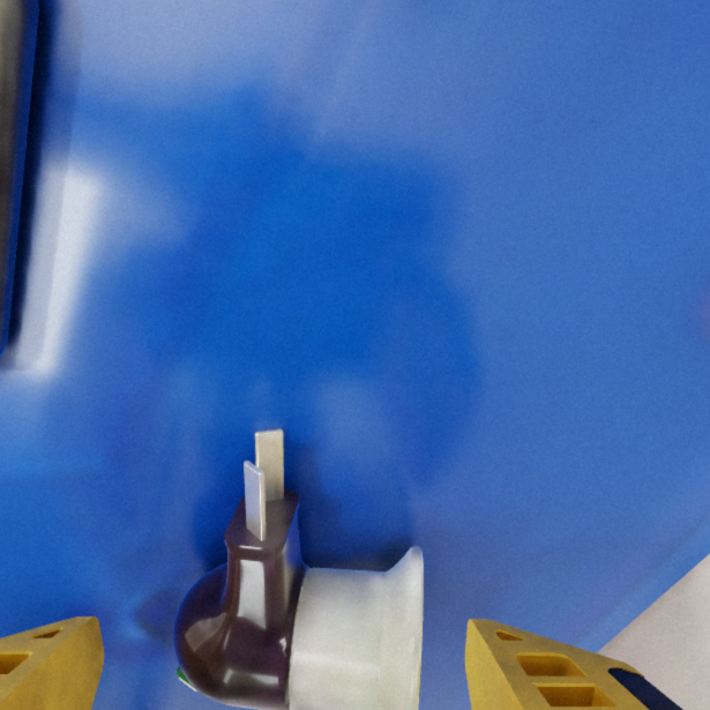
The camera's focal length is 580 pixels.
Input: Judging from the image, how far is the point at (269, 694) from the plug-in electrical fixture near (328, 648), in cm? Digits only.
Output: 1.7
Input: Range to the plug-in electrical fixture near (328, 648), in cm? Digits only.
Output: 12.3
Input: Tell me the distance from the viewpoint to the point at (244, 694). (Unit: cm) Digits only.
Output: 12.4
